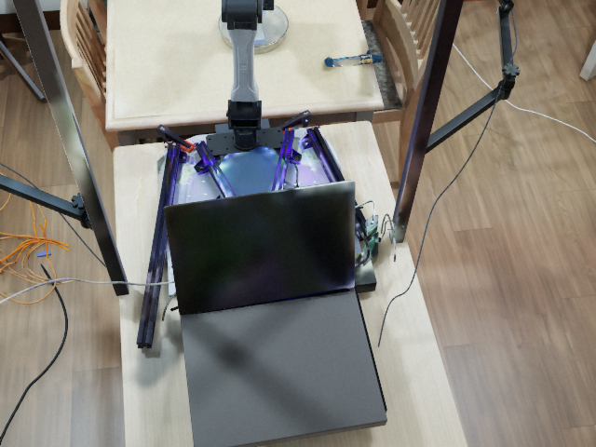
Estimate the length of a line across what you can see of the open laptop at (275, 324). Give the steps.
Physical size ≈ 47.4 cm
Edge pixels: (258, 192), (291, 441)
Apparent size = √((291 - 258)² + (441 - 192)²) = 251 px
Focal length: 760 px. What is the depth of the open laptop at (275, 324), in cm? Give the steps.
Distance = focal length · physical size / apparent size = 760 · 47.4 / 251 = 143.5 cm
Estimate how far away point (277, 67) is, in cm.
216.2
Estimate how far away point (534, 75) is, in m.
3.26
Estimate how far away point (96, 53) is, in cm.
235.5
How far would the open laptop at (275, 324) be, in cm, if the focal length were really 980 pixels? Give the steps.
Distance = focal length · physical size / apparent size = 980 · 47.4 / 251 = 185.1 cm
